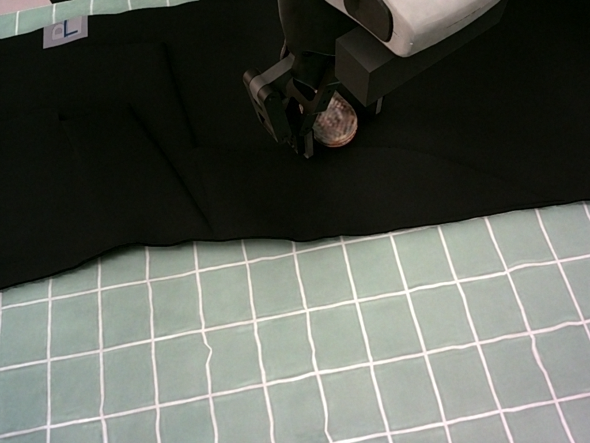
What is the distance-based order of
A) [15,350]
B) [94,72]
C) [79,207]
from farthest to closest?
[94,72] → [79,207] → [15,350]

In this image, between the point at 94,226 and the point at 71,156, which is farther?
the point at 71,156

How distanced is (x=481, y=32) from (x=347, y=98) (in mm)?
182

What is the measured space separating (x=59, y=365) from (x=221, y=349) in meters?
0.118

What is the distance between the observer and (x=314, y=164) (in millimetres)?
404

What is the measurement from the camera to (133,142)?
41.6cm

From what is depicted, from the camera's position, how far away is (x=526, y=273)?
362mm

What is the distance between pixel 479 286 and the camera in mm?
361

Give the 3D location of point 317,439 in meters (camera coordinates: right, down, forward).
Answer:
(0.015, 0.144, 0.326)

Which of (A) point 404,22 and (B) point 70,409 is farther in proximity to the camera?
(B) point 70,409

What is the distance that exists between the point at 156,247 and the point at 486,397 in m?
0.264

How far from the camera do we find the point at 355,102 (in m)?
0.429

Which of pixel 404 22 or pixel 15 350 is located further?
pixel 15 350

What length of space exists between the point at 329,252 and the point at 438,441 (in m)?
0.149

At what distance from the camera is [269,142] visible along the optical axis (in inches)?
16.49

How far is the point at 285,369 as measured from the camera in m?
0.345

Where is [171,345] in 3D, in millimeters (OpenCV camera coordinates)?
(-89, 90, 357)

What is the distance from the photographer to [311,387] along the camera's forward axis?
33.9cm

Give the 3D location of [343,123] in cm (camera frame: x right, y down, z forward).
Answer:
(3.9, -8.0, 40.2)

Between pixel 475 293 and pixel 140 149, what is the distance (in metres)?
0.290

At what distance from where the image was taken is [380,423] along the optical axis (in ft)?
1.076

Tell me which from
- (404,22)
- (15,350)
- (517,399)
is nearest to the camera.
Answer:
(404,22)

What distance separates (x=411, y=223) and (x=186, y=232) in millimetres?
172
